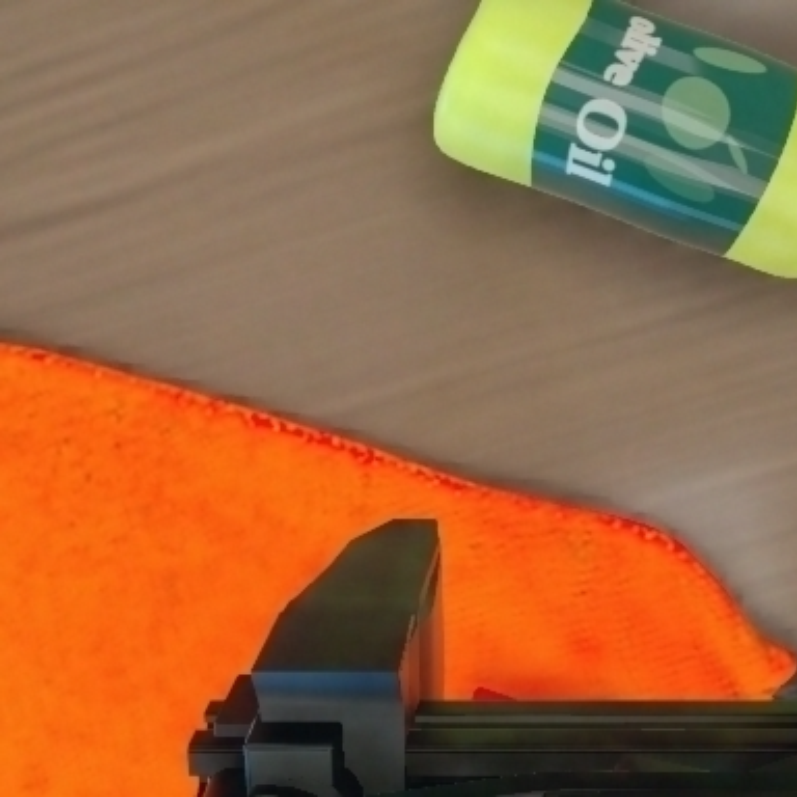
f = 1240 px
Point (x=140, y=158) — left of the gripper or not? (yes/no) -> yes
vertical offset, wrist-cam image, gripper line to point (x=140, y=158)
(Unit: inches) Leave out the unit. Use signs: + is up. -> +2.2
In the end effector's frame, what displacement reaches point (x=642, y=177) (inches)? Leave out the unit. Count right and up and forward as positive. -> (+0.1, +2.2, +1.3)
